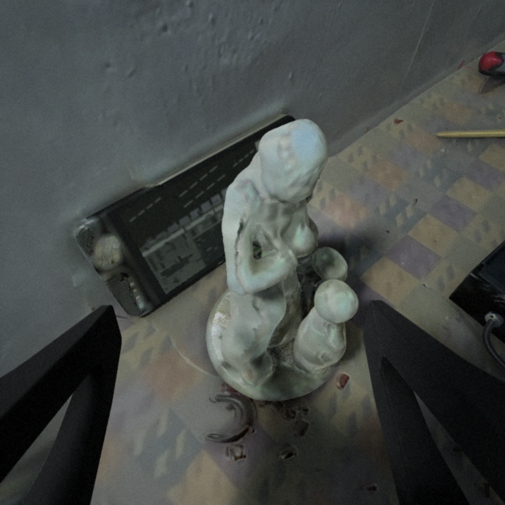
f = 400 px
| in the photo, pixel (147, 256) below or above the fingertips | above |
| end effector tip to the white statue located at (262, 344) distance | 0.091 m |
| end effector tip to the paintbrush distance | 0.339 m |
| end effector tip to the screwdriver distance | 0.416 m |
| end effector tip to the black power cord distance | 0.188 m |
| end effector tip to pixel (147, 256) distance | 0.138 m |
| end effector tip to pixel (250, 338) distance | 0.084 m |
